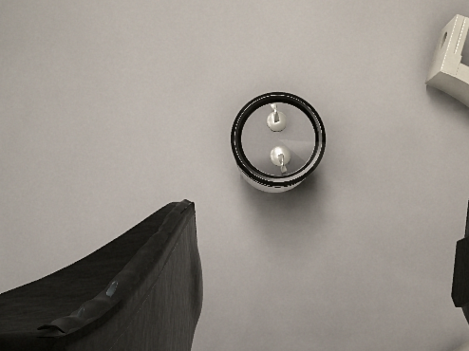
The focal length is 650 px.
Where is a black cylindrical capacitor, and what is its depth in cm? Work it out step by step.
Pixel: (278, 143)
Opposite edges: (263, 93), (294, 187)
Size in pixels = sqrt((294 - 263)^2 + (187 - 93)^2) = 99 px
Physical size ≈ 2.9 cm
Depth = focal length * physical size / size in pixels = 650 * 2.9 / 99 = 19.0 cm
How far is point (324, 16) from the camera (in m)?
0.237
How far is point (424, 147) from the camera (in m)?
0.236
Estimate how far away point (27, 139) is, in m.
0.226
